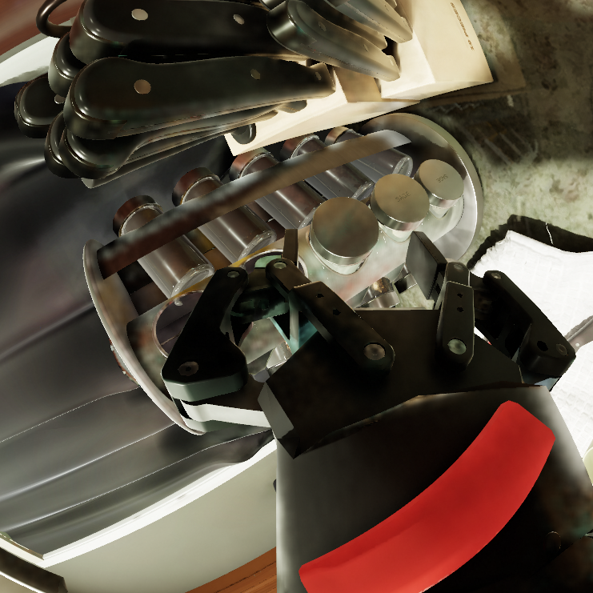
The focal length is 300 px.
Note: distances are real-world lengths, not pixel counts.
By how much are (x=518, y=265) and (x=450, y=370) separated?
0.759ft

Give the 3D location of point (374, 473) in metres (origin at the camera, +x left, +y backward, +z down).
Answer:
(-0.012, -0.038, 0.026)

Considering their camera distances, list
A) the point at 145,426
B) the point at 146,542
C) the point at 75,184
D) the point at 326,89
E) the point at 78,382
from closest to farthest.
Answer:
1. the point at 326,89
2. the point at 75,184
3. the point at 78,382
4. the point at 145,426
5. the point at 146,542

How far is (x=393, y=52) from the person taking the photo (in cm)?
13.6

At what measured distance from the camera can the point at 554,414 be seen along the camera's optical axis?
0.038 m

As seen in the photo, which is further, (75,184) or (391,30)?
(75,184)

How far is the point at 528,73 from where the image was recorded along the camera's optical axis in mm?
143

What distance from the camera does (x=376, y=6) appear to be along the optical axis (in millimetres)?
76

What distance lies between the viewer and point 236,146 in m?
0.175

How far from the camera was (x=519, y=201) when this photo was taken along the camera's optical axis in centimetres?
22.3

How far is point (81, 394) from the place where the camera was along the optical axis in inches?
16.45

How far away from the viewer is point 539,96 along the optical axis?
0.148 m

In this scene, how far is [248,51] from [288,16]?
0.027 m

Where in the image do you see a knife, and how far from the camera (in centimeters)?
(100, 98), 4.5 centimeters

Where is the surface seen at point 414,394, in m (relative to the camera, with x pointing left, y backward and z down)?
(-0.031, -0.071, 0.025)

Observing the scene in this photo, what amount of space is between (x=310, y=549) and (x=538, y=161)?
0.999 feet

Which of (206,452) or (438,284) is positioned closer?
(438,284)

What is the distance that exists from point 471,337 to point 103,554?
1140 millimetres
